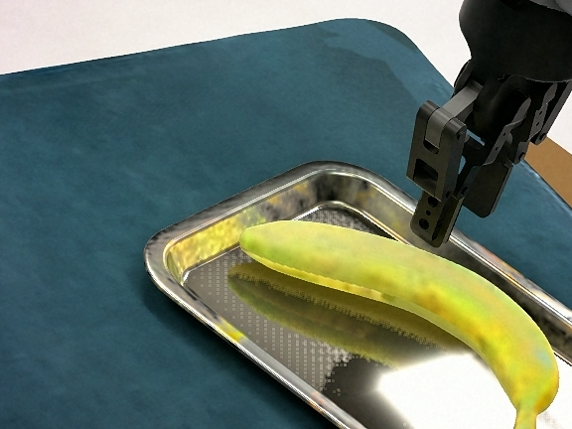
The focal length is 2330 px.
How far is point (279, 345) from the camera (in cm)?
119.5
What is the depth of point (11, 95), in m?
1.30
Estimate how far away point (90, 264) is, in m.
1.20
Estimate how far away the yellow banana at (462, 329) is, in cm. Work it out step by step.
Physical span ≈ 16.6 cm
Edges: (295, 220), (558, 391)
Span in the image = √((558 - 295)² + (391 - 220)²) = 314 px
Distance = focal length × physical span / span in the image = 2330 × 16.6 / 314 = 123.2 cm
